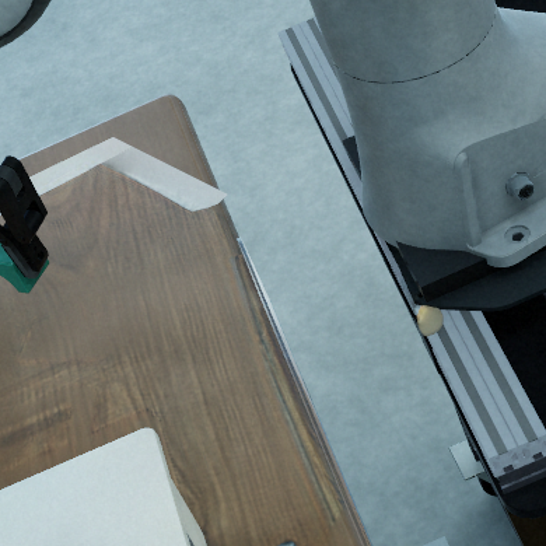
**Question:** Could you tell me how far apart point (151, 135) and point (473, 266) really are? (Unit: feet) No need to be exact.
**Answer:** 1 ft

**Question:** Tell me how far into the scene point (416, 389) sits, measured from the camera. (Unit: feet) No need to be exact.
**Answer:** Somewhere near 6 ft.

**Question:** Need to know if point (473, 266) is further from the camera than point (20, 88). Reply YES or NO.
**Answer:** NO

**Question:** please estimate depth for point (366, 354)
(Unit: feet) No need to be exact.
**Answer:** Close to 6 ft.

